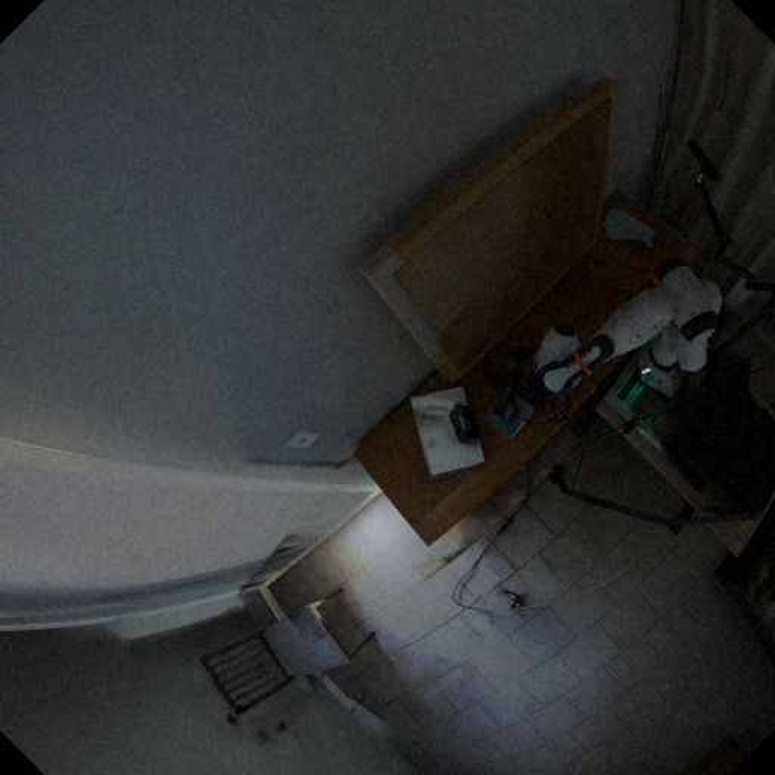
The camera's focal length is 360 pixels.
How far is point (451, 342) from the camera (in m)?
1.08
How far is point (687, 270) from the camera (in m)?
0.60
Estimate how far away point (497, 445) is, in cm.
125.1
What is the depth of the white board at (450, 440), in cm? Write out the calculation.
True size ≈ 31.4 cm
Edge pixels: (439, 392), (458, 472)
Apparent size = √((458 − 439)² + (472 − 392)²) = 82 px
Distance = focal length × true size / apparent size = 360 × 31.4 / 82 = 137.9 cm
